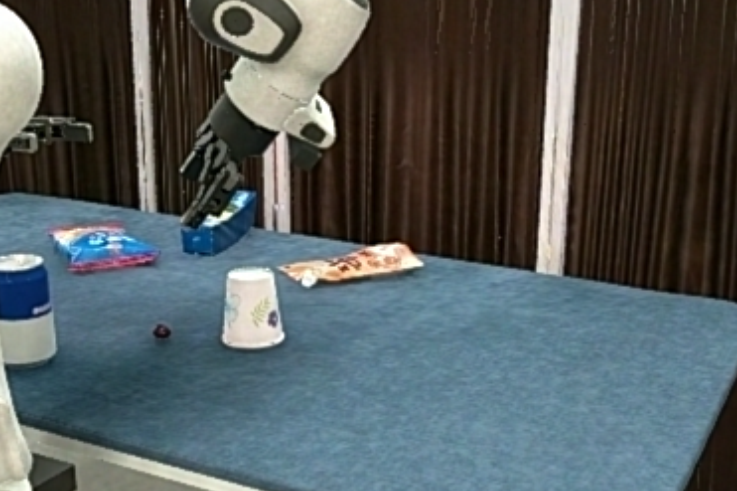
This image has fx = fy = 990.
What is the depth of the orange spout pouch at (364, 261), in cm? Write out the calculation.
True span ≈ 19.9 cm
Edge pixels: (280, 268), (414, 257)
Span in the image = √((414 − 280)² + (268 − 257)²) = 134 px
Depth = focal length × true span ÷ span in the image = 990 × 19.9 ÷ 134 = 147.0 cm
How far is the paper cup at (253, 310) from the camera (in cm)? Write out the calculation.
True span ≈ 9.6 cm
Edge pixels: (253, 268), (253, 347)
Span in the image = 347 − 268 = 79 px
Depth = focal length × true span ÷ span in the image = 990 × 9.6 ÷ 79 = 120.3 cm
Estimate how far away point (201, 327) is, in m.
1.222
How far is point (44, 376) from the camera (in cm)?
106.2
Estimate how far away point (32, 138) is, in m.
1.196
